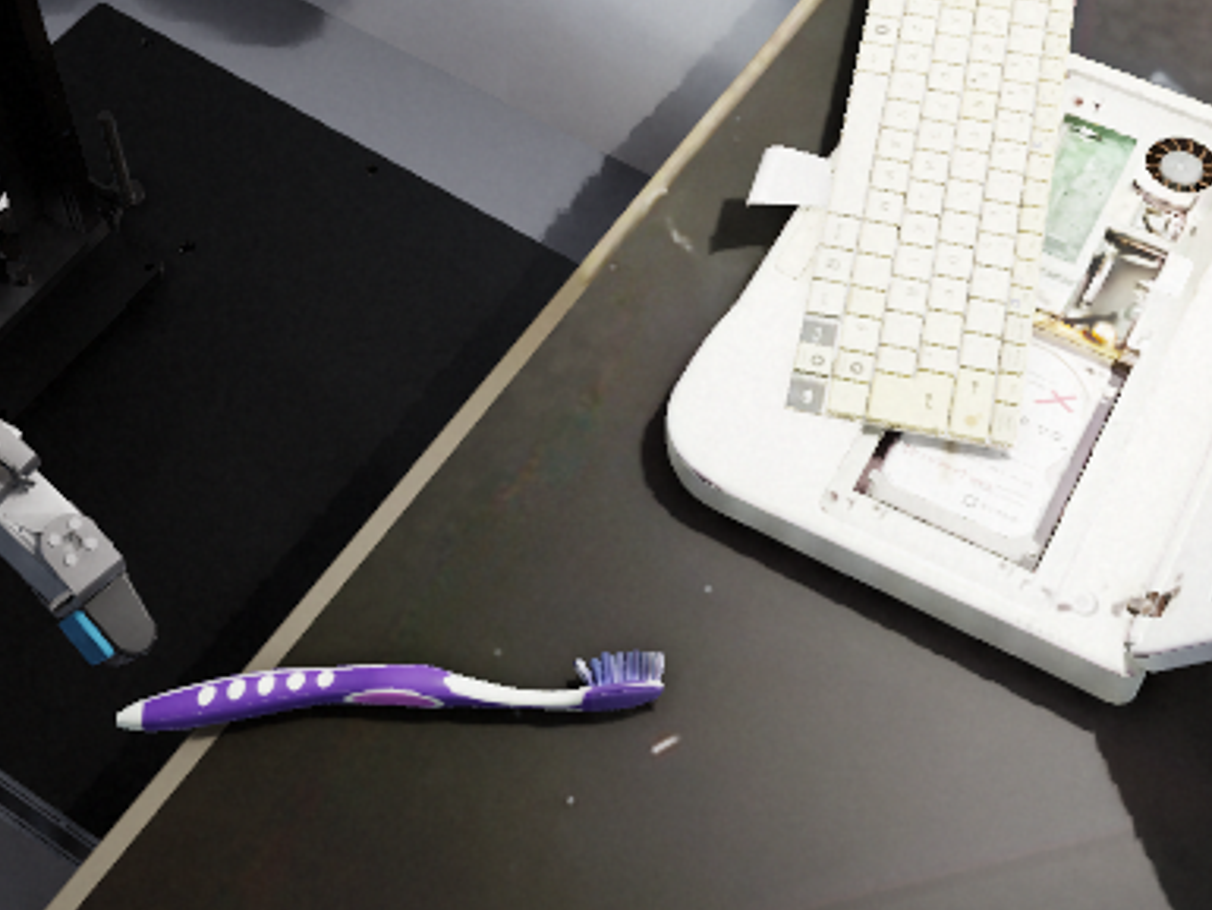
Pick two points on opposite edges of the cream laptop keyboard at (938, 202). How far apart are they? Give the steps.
Physical size ≈ 12.2 cm
Opposite edges: (755, 178), (1044, 216)
Size in pixels = √((1044 − 755)² + (216 − 178)²) = 291 px
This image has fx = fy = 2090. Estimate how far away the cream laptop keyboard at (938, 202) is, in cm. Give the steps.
Depth = focal length × physical size ÷ size in pixels = 2090 × 12.2 ÷ 291 = 87.6 cm
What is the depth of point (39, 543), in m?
0.663
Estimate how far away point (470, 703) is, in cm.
75.3
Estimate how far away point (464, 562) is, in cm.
79.7
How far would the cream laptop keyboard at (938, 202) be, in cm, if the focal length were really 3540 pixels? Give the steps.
Depth = focal length × physical size ÷ size in pixels = 3540 × 12.2 ÷ 291 = 148.4 cm
